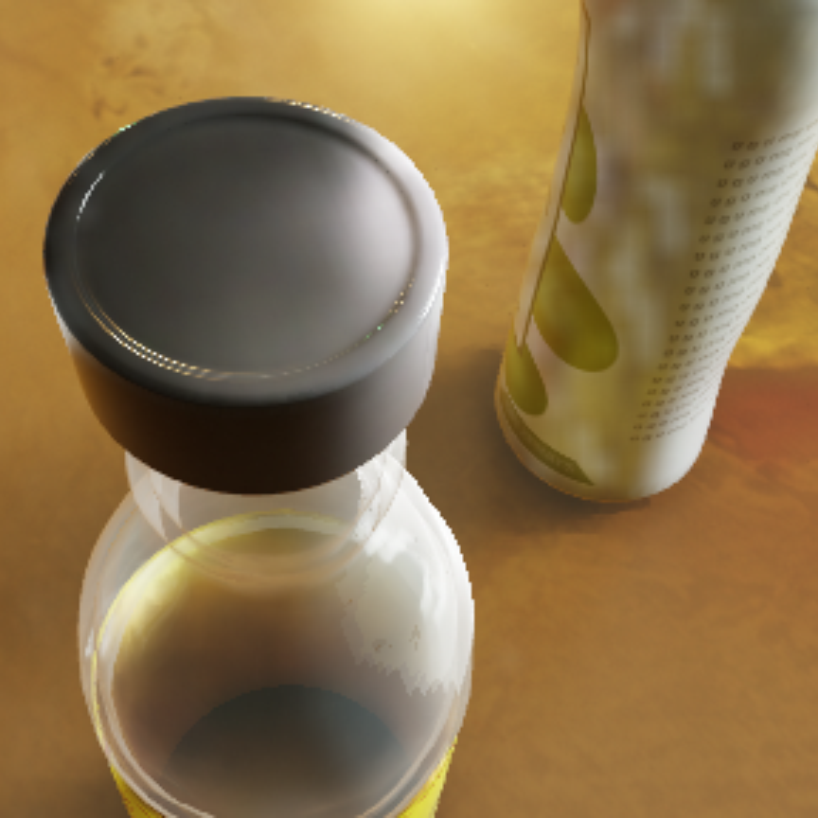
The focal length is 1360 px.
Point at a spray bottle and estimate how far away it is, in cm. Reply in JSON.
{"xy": [631, 356], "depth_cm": 28.0}
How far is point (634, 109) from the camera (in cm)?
22.8
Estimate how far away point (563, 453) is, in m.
0.321
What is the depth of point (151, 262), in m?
0.120
